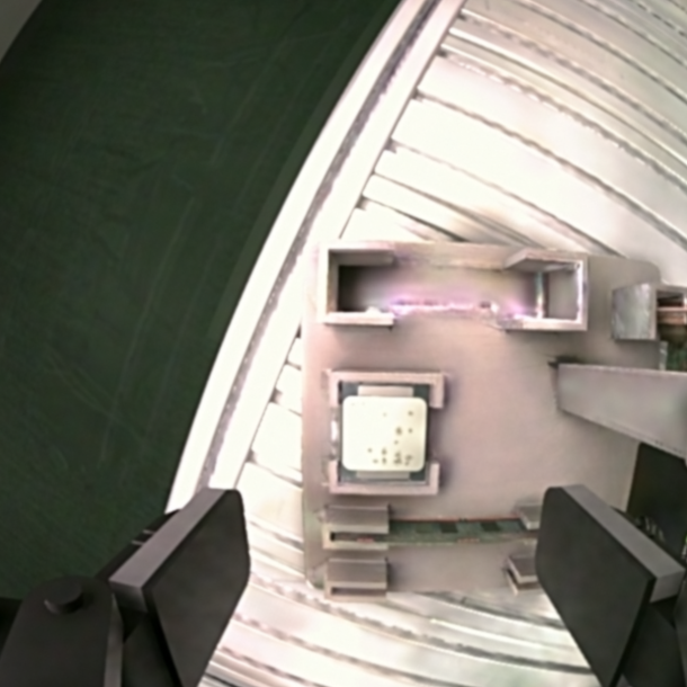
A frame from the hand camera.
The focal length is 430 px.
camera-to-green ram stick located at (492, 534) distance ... 20.2 cm.
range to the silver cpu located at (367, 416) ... 21.2 cm.
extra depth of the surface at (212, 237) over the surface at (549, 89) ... 87.1 cm.
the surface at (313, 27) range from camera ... 105.1 cm.
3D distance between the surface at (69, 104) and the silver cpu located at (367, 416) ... 160.8 cm.
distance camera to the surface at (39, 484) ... 117.0 cm.
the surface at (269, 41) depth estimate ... 106.3 cm.
